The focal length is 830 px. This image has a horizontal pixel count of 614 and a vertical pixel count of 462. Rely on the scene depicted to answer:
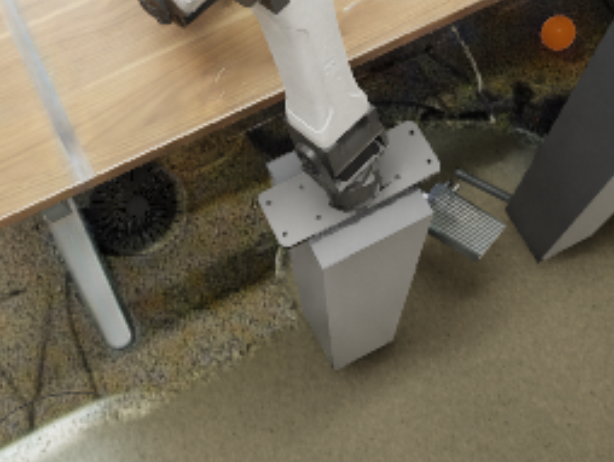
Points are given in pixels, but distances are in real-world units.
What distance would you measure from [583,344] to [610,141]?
0.639 metres

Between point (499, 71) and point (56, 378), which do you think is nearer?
point (56, 378)

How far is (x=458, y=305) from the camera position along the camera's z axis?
5.799 ft

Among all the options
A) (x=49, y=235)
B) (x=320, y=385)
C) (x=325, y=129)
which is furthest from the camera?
(x=49, y=235)

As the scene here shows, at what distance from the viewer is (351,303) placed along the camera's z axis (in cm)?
116.7

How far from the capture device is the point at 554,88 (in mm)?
1898

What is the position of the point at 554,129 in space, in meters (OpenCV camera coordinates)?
(0.422, -0.172, 1.391)

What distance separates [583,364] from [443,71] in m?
0.735

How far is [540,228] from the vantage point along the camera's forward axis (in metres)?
1.672

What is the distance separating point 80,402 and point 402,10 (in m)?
1.137

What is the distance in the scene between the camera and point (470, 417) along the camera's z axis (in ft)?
5.574

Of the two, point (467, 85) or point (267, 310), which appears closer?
point (267, 310)

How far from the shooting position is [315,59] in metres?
0.679

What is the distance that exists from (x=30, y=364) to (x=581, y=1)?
1511 mm

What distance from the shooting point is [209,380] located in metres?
1.747

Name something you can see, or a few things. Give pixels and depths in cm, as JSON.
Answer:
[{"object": "floor fan", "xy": [155, 201], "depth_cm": 184.8}]

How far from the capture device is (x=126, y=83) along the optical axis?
985mm

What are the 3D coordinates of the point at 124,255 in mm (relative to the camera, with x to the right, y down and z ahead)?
(-399, 53, 1836)
